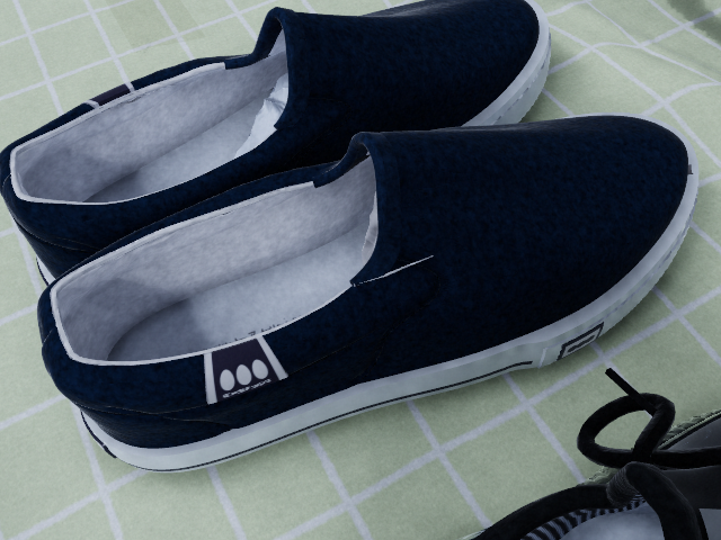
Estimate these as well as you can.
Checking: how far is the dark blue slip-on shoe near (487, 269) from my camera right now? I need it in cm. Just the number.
21.5
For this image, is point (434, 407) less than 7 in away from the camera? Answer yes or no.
No
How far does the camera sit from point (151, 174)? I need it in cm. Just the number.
28.8
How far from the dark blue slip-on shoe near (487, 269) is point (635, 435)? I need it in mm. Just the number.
93
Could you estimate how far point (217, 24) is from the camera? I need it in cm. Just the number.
37.4
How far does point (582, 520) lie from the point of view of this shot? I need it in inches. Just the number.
6.7
